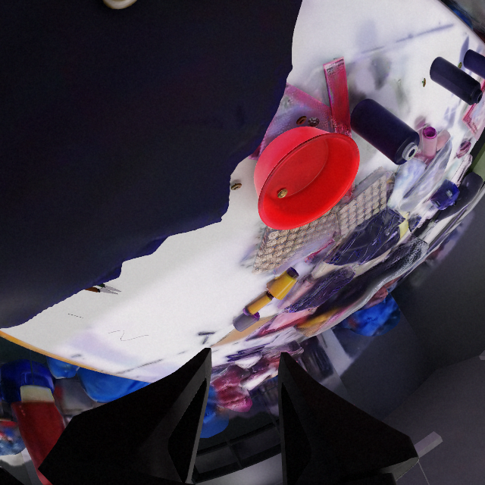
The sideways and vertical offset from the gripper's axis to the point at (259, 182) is 0.3 in right and 3.1 in up.
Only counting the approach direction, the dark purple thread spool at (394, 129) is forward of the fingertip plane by 7.1 in.
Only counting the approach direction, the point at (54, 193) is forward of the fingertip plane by 0.4 in.
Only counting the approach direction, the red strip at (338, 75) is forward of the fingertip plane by 7.0 in.
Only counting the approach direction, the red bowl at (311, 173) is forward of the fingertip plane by 10.9 in.
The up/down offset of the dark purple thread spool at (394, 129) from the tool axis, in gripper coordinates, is 6.1 in up.
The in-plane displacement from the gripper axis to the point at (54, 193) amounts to 4.1 in left and 3.2 in up.
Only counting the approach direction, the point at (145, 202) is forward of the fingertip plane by 3.5 in.
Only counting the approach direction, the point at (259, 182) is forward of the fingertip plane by 7.7 in.
